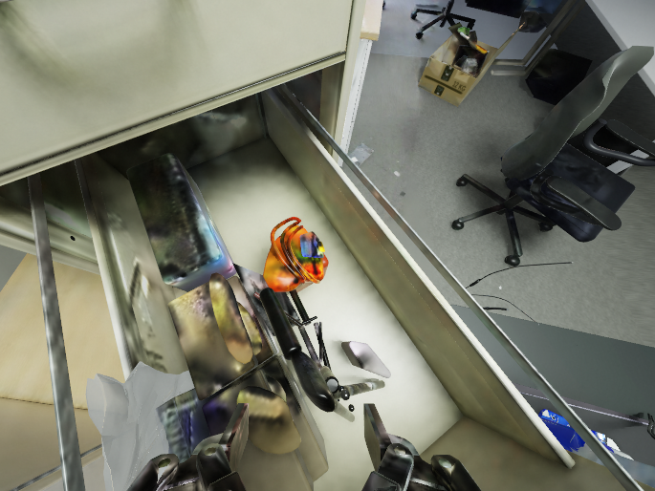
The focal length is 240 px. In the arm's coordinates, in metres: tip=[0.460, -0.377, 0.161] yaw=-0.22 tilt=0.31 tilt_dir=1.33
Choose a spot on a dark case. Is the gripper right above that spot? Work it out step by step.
Dark case: at (152, 184)
Where the gripper would land: (306, 373)
Offset right in the picture ≈ -0.253 m
Offset up in the picture ≈ 0.271 m
Picture right, in the arm's axes = (cos(yaw), sin(yaw)) = (cos(-0.22), sin(-0.22)) = (0.976, -0.218)
Picture up, in the arm's axes = (-sin(yaw), cos(yaw)) = (0.218, 0.976)
Move = offset right × picture right + offset up × picture up = -0.253 × (0.976, -0.218) + 0.271 × (0.218, 0.976) = (-0.188, 0.320) m
Target = tip + move = (0.460, -0.377) + (-0.188, 0.320) = (0.272, -0.057) m
Distance to move = √((-0.188)² + 0.320²) = 0.371 m
Lined up (within 0.02 m)? 0.371 ≥ 0.02, so no
